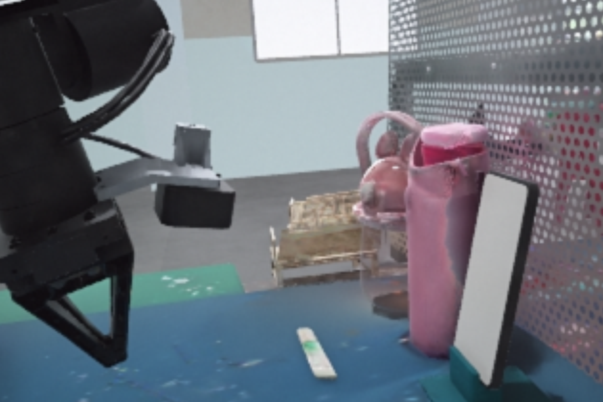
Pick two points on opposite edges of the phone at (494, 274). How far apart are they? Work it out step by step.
Actual span ≈ 14.4 cm
Endpoints: (476, 369), (513, 176)
Span in pixels = √((513 - 476)² + (369 - 176)²) = 197 px
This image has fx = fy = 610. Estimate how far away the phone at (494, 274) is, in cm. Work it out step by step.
Distance = focal length · actual span / span in pixels = 610 · 14.4 / 197 = 44.6 cm
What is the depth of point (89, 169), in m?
0.343
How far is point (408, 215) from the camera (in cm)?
54.5
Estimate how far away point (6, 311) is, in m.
0.723
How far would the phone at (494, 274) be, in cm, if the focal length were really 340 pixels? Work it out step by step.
Distance = focal length · actual span / span in pixels = 340 · 14.4 / 197 = 24.9 cm
